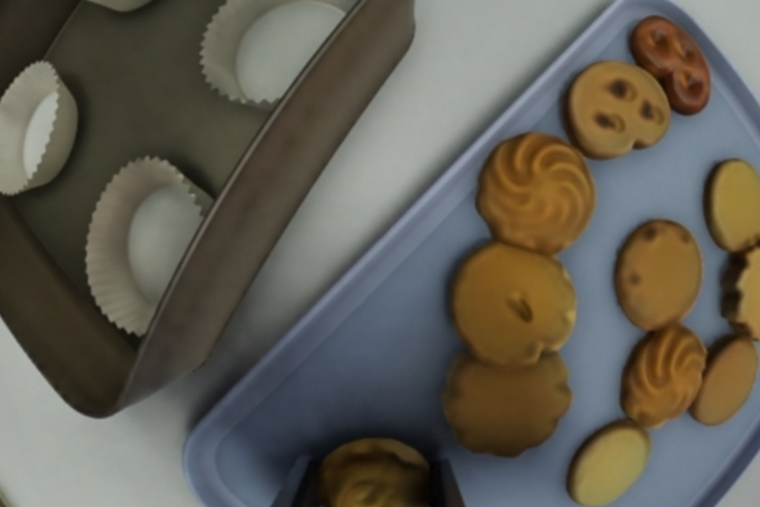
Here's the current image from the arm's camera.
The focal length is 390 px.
**Depth to the white paper cup seen at (36, 120), please. Round it. Tell me briefly.**
Roughly 0.13 m.

**In this wrist-cam shot, is the white paper cup seen at (36, 120) right of the fingers?**
No.

**How big a vertical shift, in the end effector's frame, aims the gripper at the white paper cup seen at (36, 120)? Round it. Tell me briefly.**
Estimate: 0.15 m up.

